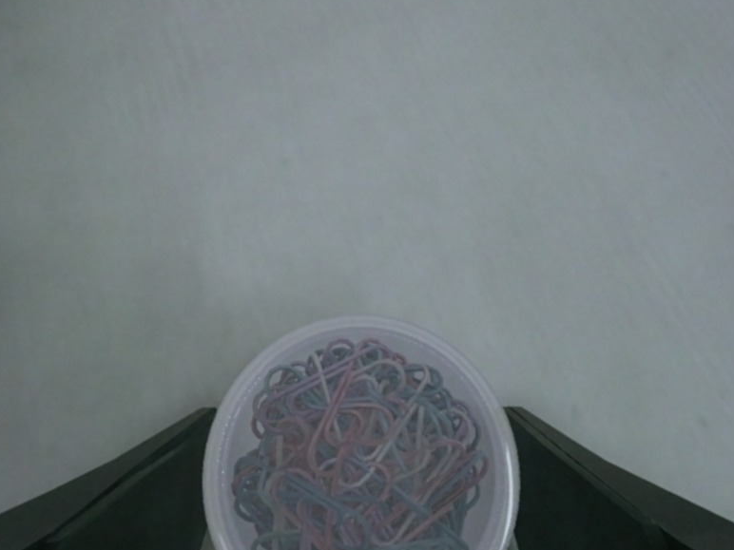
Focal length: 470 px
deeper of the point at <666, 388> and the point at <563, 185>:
point at <563, 185>
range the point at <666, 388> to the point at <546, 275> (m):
0.045
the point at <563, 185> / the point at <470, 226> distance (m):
0.034
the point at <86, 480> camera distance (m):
0.072
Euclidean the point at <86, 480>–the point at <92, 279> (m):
0.085
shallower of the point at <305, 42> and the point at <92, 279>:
point at <92, 279>
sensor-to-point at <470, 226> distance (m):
0.149
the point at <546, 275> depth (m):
0.144
